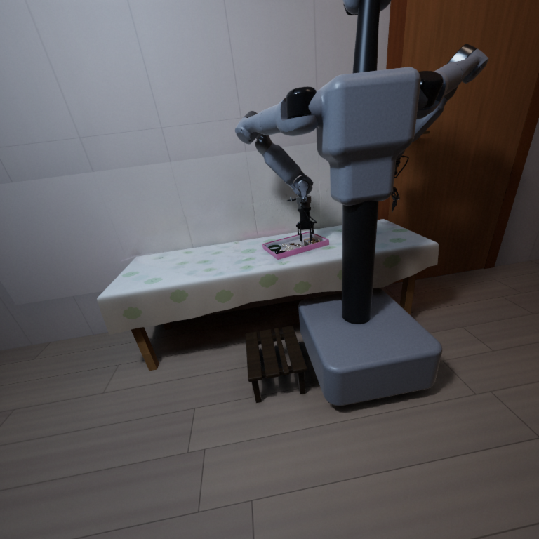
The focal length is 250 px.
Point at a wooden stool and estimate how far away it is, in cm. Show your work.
Position in the image: (267, 356)
Endpoints: (247, 369), (303, 358)
Apparent size = sqrt((303 - 247)^2 + (369 - 358)^2) = 57 px
Actual size: about 24.8 cm
Distance from the camera = focal length * actual size / apparent size = 250 * 24.8 / 57 = 108.8 cm
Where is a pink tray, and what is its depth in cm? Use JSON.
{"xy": [301, 249], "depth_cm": 129.0}
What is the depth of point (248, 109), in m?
1.313
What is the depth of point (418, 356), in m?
0.944
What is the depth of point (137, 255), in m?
1.564
